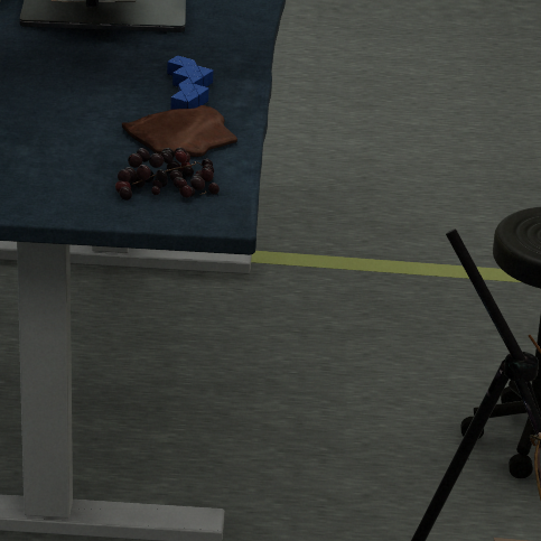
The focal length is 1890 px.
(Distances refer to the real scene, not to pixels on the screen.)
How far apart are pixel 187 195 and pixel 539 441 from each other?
64.3 cm

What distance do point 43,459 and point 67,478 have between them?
0.06 m

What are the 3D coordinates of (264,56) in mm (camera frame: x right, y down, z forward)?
(-10, -381, 3355)

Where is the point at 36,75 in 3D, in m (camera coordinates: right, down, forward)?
(-0.404, -0.337, 3.245)

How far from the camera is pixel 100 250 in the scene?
411.8cm

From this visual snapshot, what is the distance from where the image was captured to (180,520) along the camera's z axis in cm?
330.3

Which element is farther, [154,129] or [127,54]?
[127,54]

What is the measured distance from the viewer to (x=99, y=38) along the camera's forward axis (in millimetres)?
3397

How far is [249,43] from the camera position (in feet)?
11.17

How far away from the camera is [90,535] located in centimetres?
329.6

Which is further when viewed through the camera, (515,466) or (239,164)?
(515,466)

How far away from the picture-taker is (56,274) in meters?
3.05

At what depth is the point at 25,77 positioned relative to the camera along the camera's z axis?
10.613ft

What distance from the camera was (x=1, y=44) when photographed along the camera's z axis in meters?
3.36

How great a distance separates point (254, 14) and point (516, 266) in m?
0.69

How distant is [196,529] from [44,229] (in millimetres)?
750

